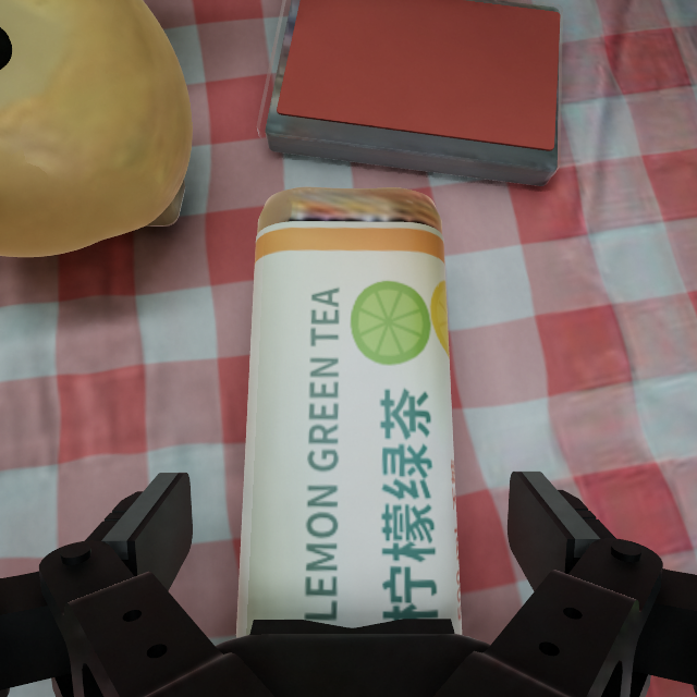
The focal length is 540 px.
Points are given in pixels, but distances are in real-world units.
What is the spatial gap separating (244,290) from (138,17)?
0.314ft

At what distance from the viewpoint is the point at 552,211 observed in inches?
8.83

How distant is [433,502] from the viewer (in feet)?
0.46

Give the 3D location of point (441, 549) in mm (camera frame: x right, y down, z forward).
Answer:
(24, 51, 137)

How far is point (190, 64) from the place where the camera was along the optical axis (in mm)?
241

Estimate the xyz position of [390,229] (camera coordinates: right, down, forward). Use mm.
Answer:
(12, -35, 157)

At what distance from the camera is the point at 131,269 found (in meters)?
0.22

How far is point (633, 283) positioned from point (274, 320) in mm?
151

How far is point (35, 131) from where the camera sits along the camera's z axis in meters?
0.14

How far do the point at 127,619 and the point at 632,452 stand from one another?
183 millimetres

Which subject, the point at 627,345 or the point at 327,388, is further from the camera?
the point at 627,345

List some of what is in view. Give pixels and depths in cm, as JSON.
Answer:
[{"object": "tea bottle", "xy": [382, 383], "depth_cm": 14.5}]

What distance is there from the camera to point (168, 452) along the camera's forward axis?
19.8 centimetres

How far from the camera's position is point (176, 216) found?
0.712 ft

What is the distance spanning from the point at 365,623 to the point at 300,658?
60mm

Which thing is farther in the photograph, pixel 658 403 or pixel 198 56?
pixel 198 56

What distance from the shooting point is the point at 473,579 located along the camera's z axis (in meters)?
0.19

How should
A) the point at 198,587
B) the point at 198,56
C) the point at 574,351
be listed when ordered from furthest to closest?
the point at 198,56 → the point at 574,351 → the point at 198,587
